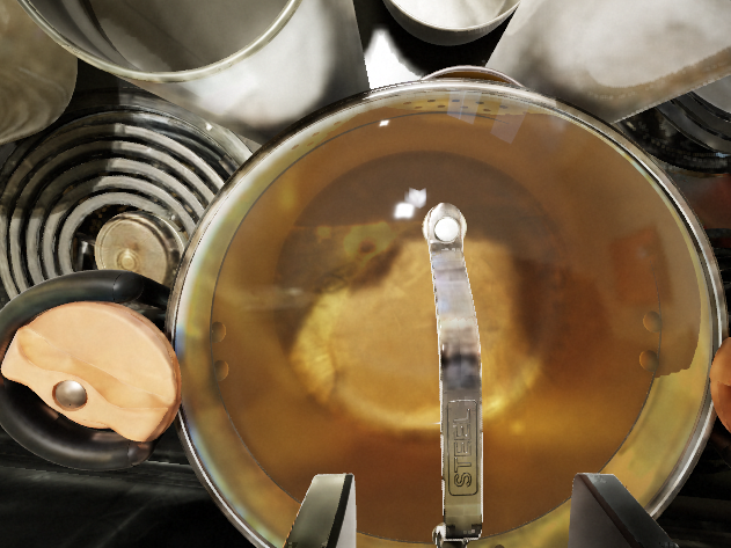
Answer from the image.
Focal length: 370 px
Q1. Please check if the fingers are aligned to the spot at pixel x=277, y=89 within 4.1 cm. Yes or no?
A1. no

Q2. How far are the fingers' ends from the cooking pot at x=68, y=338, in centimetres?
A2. roughly 15.2 cm

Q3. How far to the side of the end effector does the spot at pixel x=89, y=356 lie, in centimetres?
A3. 12.7 cm to the left

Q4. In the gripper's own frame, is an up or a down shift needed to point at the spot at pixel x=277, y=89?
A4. up

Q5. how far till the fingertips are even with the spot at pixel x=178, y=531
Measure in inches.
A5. roughly 6.6 in

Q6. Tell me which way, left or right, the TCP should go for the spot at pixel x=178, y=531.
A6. left

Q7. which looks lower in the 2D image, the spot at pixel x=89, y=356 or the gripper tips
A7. the gripper tips

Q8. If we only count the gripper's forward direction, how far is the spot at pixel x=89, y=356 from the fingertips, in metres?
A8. roughly 0.068 m

